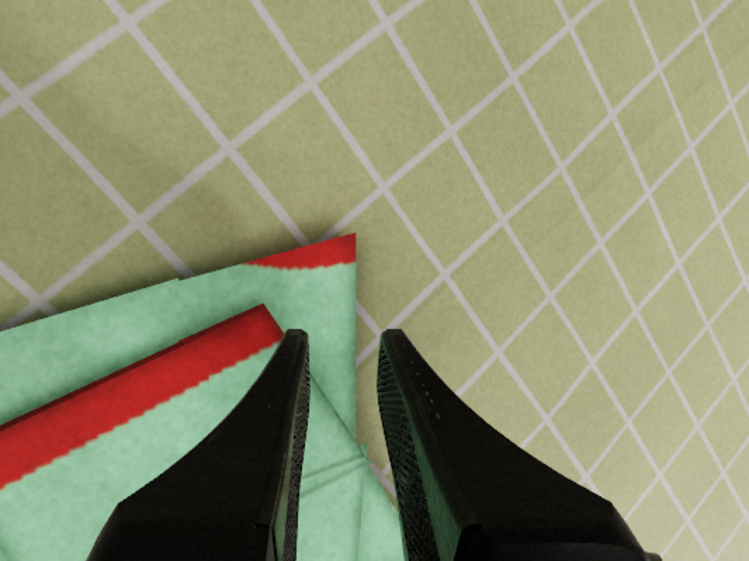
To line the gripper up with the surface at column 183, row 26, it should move 5.1 centimeters to the left and 8.6 centimeters up.
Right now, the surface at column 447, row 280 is 7.5 centimeters from the gripper tips.
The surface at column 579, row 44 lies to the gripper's right.
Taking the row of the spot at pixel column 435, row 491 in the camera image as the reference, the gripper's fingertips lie above it.
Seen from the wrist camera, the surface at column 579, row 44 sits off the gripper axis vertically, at 8.2 centimeters up.
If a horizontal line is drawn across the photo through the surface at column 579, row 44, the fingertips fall below it.
